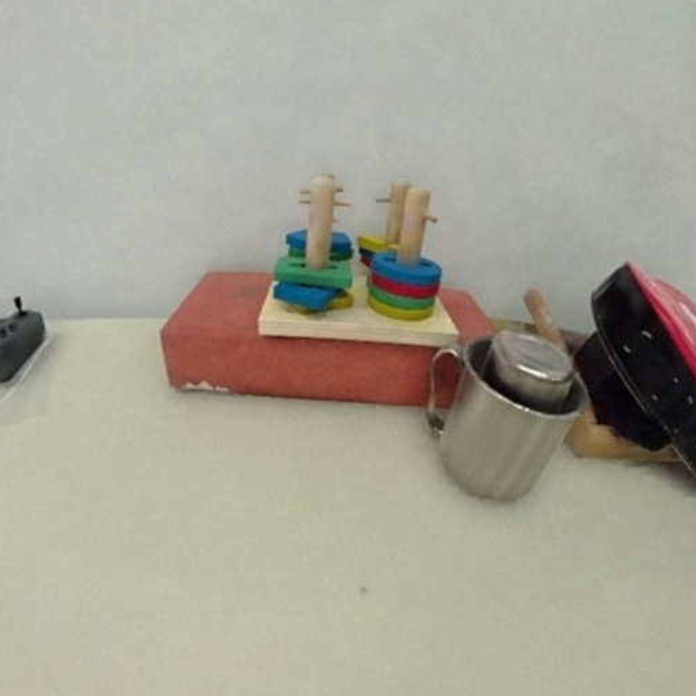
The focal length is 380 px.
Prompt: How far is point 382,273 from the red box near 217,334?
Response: 10.9 cm

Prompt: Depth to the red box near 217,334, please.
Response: 22.9 cm

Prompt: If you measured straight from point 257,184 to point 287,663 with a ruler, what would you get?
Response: 33.4 cm

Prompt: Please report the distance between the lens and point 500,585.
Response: 14.8 cm

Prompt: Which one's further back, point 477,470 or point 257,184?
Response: point 257,184

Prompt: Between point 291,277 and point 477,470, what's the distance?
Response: 15.5 cm

